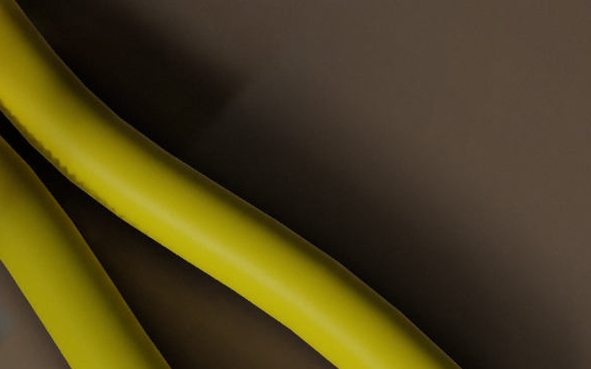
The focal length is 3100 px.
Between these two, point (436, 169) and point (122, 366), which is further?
point (436, 169)

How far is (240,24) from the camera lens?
623 millimetres

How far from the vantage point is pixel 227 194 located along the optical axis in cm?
59.0

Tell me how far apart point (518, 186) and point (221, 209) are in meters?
0.063

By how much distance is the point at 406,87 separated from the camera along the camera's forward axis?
0.618 meters

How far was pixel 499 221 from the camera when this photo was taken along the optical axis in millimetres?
606

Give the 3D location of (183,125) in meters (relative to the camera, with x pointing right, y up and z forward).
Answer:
(-0.022, 0.012, 0.612)

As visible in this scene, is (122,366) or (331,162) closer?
(122,366)

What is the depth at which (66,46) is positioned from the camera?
0.619m

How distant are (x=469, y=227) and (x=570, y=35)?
0.160 ft

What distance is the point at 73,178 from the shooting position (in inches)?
23.45

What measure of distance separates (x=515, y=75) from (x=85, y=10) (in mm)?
87

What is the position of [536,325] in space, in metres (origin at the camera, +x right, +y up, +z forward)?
(0.046, -0.027, 0.596)

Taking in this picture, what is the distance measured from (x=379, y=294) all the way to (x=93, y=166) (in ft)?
0.199

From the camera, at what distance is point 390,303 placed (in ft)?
1.958

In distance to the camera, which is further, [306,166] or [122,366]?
[306,166]

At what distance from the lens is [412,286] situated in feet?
1.964

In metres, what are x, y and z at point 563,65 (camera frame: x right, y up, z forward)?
(0.054, 0.024, 0.622)

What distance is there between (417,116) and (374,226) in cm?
2.6

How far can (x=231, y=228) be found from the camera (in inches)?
23.01

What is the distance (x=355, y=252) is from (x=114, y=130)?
53 millimetres
